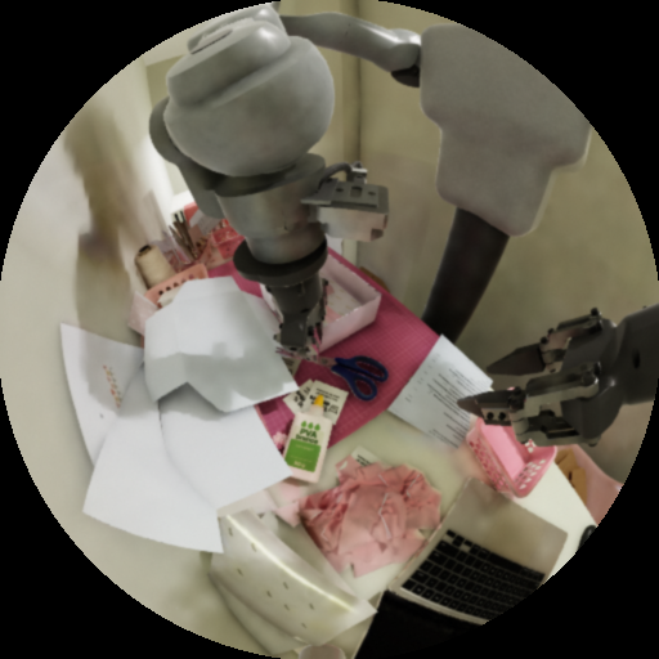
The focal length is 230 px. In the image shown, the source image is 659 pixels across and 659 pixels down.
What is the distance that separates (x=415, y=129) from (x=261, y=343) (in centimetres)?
98.4

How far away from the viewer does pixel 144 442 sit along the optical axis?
0.184 meters

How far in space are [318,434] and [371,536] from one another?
0.166 m

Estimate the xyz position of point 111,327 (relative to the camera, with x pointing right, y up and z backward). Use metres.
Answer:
(-0.371, 0.003, -0.265)

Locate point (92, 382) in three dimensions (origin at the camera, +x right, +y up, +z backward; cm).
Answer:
(-28.2, -6.3, -16.1)

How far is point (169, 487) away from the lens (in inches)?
5.97

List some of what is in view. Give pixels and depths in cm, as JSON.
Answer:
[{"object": "white folded sheet", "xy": [246, 367], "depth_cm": 32.2}]

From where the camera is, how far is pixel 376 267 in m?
1.346

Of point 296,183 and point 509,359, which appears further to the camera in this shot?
point 509,359

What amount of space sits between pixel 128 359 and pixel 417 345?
527mm

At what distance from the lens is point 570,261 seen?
0.392m

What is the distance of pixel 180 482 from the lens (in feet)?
0.554

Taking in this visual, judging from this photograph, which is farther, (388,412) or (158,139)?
(388,412)

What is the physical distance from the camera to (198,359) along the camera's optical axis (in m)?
0.304

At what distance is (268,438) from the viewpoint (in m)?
0.242

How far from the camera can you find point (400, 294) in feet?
4.119

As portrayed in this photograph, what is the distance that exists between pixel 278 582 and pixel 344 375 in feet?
1.022

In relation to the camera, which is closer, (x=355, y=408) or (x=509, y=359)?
(x=509, y=359)
